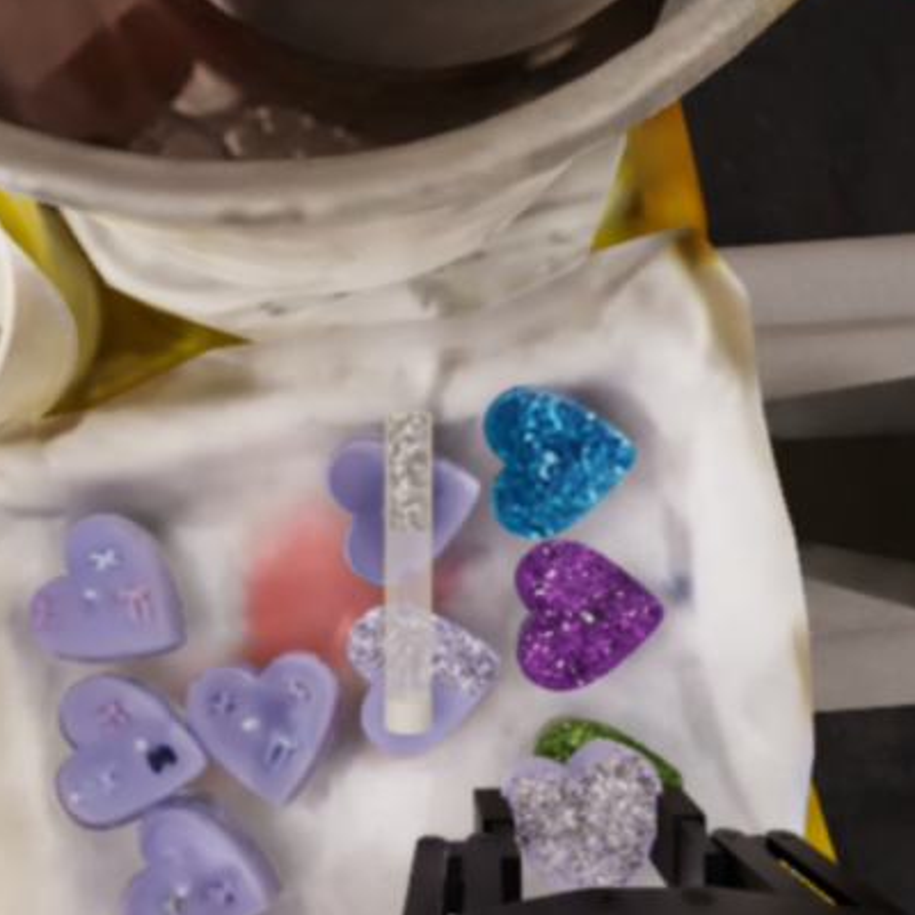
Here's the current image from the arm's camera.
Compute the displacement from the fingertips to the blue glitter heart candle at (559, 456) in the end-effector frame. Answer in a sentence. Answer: 0.1 centimeters left, 8.5 centimeters up and 1.6 centimeters forward to get there.
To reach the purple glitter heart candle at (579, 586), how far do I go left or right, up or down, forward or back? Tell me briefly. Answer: Should be 0.4 centimeters right, 5.3 centimeters up and 1.6 centimeters forward.
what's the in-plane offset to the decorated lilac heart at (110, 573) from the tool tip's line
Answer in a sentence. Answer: Move 11.2 centimeters left and 5.6 centimeters up to align with the decorated lilac heart at (110, 573).
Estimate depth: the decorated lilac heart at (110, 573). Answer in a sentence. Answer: I'd estimate 20.9 centimeters.
